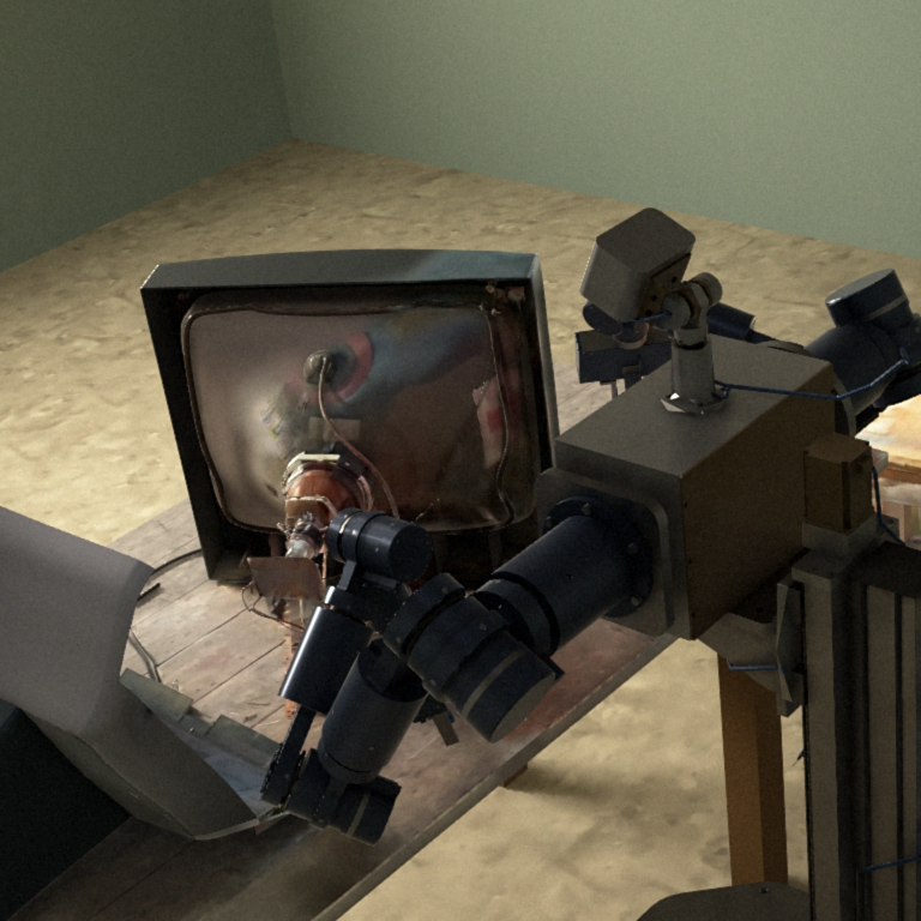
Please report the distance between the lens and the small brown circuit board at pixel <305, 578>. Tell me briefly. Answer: The small brown circuit board at pixel <305, 578> appears at a camera distance of 7.6 feet.
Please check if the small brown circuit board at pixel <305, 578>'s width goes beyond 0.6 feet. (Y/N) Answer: N
